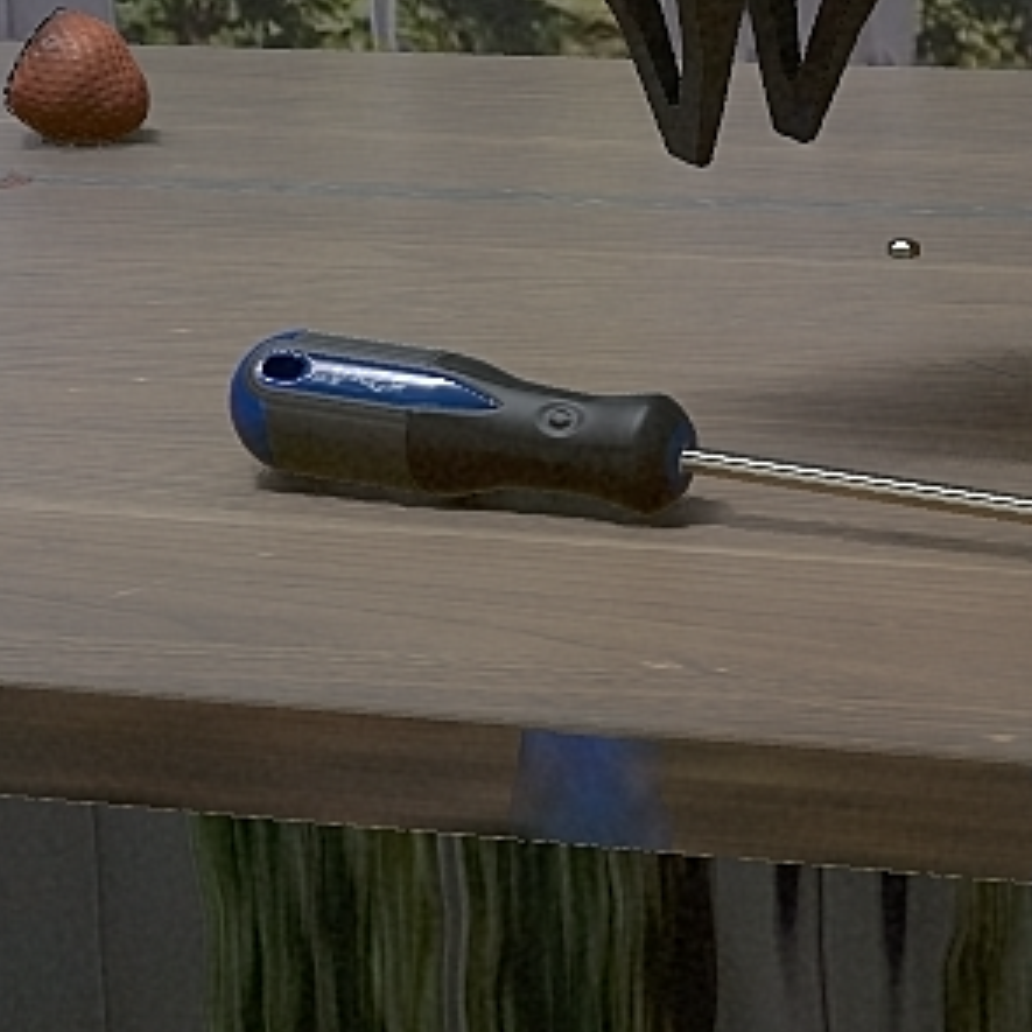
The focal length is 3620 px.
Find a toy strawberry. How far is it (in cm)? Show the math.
Location: (110, 99)
Endpoints: (21, 52), (146, 115)
Apparent span = √((146 - 21)² + (115 - 52)²) = 140 px
True span ≈ 4.8 cm
Depth = focal length × true span / apparent span = 3620 × 4.8 / 140 = 124.1 cm
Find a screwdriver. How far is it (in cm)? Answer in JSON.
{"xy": [655, 442], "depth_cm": 80.0}
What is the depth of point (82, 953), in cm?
160.8
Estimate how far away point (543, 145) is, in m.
1.251
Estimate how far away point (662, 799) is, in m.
0.679
